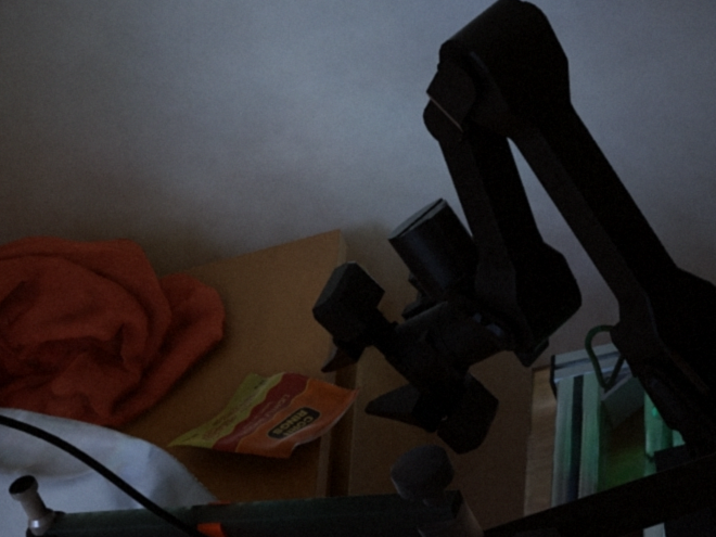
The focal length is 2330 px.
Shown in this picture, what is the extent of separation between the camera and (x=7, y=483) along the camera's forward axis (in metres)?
1.747

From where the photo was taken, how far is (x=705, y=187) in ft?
7.590

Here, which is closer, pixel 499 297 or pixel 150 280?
pixel 499 297

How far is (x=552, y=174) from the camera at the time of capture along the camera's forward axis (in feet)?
5.462

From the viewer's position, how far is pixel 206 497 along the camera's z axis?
5.612 feet

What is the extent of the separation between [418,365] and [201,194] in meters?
0.506

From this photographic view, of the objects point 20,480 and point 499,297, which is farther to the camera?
point 499,297

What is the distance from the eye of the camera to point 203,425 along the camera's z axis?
6.763ft

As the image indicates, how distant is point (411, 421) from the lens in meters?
1.973

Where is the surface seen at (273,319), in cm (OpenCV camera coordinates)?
(-7.9, 4.8, 219.1)

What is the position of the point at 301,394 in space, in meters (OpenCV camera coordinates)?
(-0.050, 0.111, 2.051)

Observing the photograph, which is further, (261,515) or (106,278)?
(106,278)

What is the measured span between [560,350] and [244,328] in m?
0.398

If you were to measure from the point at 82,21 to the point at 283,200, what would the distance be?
0.274 metres

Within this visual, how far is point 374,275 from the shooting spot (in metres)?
2.394

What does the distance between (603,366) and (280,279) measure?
0.415 meters

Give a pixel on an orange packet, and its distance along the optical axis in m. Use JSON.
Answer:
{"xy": [253, 417], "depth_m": 2.035}

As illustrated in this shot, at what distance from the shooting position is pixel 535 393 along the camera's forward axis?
6.621 ft
